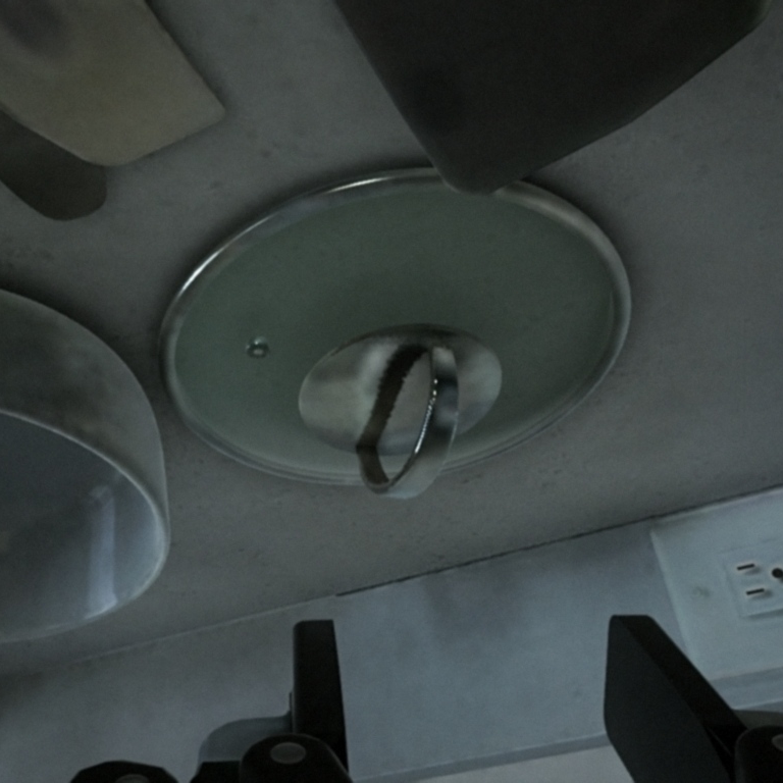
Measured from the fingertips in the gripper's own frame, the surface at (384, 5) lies 0.01 metres left, 0.12 metres up and 0.09 metres forward.
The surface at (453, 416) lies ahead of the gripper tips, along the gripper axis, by 0.17 metres.
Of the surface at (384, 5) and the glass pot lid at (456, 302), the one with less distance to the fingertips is the surface at (384, 5).
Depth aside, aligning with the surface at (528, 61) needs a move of 0.03 metres right and 0.11 metres up.
